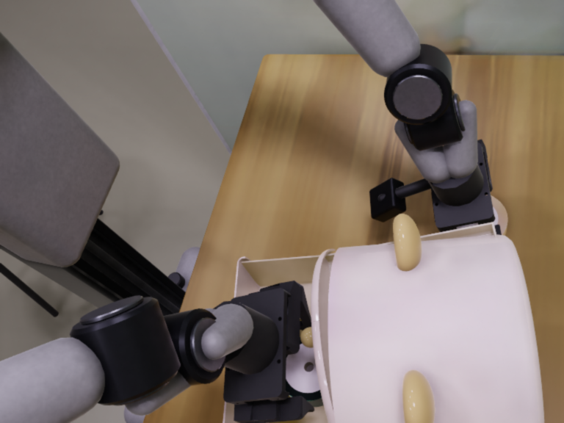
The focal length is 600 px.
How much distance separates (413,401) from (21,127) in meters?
0.480

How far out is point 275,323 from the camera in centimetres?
56.0

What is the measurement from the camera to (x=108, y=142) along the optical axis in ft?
6.890

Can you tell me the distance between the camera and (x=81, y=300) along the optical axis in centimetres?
182.3

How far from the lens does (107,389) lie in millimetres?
400

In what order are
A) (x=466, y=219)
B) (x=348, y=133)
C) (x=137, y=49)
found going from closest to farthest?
1. (x=466, y=219)
2. (x=348, y=133)
3. (x=137, y=49)

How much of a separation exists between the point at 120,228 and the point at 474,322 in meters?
1.570

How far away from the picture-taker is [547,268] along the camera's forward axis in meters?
0.742

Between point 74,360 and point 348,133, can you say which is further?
point 348,133

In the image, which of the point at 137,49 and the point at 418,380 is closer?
the point at 418,380

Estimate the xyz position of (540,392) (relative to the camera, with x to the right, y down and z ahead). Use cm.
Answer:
(20.6, 14.4, 47.5)

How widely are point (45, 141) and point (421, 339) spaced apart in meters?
0.458

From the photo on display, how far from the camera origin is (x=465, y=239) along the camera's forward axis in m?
0.580

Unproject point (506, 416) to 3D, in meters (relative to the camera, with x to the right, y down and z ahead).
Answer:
(0.180, 0.165, 0.480)

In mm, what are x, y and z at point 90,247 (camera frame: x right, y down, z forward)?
(-303, 57, 946)

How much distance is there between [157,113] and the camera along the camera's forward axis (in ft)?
6.890

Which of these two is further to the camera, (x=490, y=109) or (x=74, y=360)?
(x=490, y=109)

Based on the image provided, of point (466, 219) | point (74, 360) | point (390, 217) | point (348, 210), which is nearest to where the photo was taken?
point (74, 360)

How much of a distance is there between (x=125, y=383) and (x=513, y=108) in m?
0.687

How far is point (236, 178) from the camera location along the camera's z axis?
0.937m

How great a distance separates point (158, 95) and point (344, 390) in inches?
70.79

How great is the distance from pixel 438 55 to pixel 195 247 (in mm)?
1093

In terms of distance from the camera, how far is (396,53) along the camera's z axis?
555 mm
